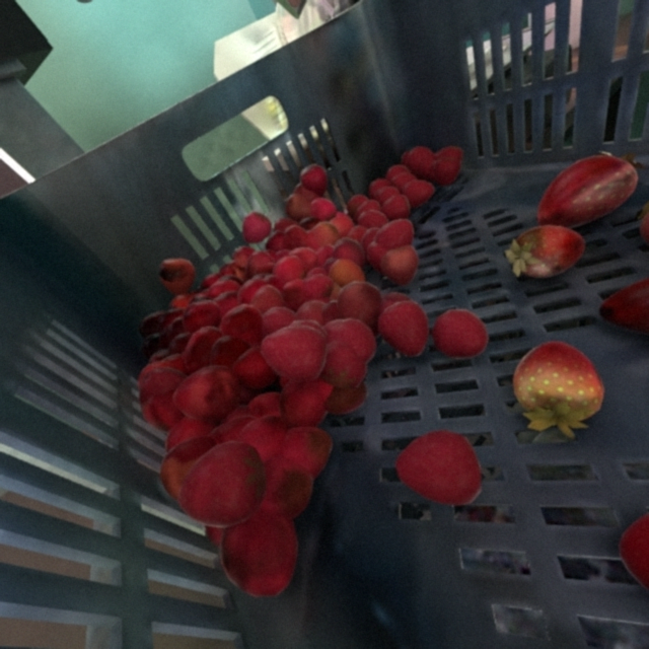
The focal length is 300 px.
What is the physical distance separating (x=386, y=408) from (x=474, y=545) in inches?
2.65

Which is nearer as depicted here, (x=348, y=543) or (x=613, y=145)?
(x=348, y=543)

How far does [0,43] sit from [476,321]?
73.6 cm

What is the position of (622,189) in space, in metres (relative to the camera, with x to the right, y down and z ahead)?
(0.168, -0.077, 0.168)

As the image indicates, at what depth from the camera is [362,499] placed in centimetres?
13.2

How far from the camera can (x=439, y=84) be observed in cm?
28.2

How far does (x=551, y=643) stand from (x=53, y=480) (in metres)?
0.151

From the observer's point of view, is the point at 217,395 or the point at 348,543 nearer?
the point at 348,543

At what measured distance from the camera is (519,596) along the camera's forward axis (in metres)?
0.093

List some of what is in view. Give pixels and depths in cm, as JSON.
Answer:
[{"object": "large red strawberry", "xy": [577, 189], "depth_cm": 17.5}]

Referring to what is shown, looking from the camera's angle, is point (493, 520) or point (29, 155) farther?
point (29, 155)

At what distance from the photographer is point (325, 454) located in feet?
0.470

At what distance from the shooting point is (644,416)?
11.3cm

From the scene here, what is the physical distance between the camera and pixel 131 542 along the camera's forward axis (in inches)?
3.71

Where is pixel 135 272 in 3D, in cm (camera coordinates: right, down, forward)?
(-16.2, -4.5, 25.3)

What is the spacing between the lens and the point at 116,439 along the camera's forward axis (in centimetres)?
12.8

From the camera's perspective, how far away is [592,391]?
0.343 ft

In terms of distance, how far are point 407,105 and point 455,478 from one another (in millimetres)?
365
